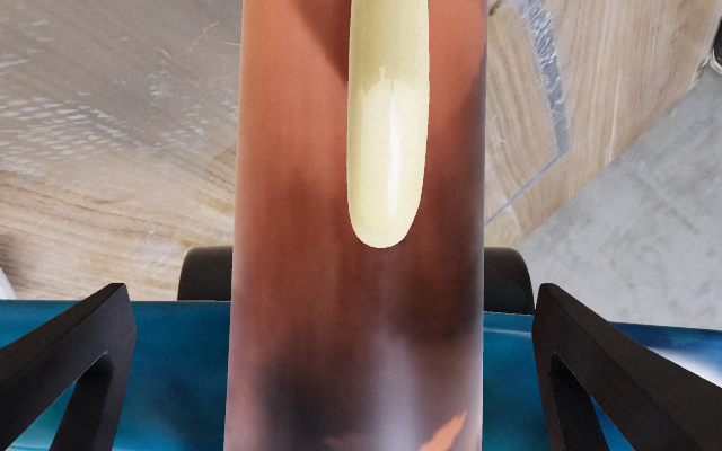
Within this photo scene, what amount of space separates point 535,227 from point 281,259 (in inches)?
38.84

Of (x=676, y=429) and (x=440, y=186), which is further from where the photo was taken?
(x=440, y=186)

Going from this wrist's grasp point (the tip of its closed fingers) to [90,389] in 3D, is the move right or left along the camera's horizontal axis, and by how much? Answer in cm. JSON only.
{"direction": "left", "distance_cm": 4.5}

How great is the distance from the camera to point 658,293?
1.018 m

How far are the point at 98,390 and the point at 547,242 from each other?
1004 millimetres

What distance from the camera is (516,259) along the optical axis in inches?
10.02

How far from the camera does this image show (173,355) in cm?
21.2

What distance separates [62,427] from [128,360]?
0.76 inches

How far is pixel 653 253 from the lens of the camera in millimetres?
1031

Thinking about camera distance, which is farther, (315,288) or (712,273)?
(712,273)

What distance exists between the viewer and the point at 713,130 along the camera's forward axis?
3.409 feet

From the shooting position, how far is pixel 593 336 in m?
0.115

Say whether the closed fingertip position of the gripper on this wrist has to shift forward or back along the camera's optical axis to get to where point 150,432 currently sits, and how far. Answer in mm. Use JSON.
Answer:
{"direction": "forward", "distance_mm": 81}

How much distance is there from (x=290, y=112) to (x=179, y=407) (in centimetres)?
14.7

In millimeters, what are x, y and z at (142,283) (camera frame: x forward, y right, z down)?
(460, -142, 38)

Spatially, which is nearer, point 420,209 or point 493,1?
point 420,209

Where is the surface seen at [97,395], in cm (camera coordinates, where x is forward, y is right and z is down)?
(13.4, -5.0, 3.2)

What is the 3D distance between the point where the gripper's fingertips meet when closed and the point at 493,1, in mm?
386

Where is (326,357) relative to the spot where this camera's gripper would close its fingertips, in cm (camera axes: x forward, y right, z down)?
(-2.2, 0.0, 0.7)

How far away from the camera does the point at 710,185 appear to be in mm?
1026

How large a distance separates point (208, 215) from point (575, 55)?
38.9cm

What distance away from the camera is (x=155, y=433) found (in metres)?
0.230

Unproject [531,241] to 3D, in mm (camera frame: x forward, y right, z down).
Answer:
(1088, 263, 25)

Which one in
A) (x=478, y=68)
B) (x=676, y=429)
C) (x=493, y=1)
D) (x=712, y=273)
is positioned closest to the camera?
(x=676, y=429)

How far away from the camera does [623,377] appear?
0.335 ft

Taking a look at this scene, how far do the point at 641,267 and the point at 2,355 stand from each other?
1.035m

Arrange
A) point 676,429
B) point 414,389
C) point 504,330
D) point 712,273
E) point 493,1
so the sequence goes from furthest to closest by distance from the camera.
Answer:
1. point 712,273
2. point 493,1
3. point 504,330
4. point 414,389
5. point 676,429
